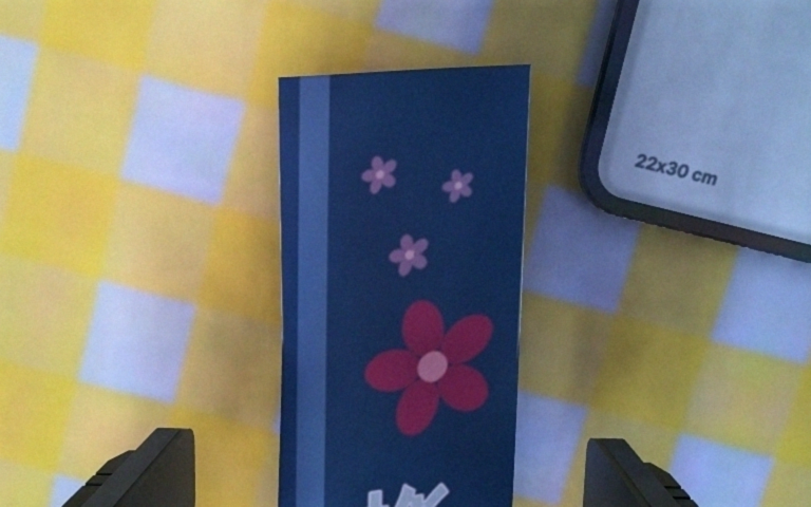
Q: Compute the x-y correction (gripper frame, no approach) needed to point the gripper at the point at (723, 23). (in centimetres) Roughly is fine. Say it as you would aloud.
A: right eight centimetres, up ten centimetres
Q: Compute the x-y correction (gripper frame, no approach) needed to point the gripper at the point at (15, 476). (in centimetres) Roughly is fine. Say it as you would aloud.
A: left ten centimetres, down two centimetres
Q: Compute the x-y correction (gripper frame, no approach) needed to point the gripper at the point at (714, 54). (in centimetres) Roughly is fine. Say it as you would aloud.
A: right eight centimetres, up ten centimetres
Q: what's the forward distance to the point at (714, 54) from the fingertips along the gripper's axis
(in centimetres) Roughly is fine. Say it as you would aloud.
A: three centimetres
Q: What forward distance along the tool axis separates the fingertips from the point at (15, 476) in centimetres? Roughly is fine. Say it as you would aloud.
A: three centimetres
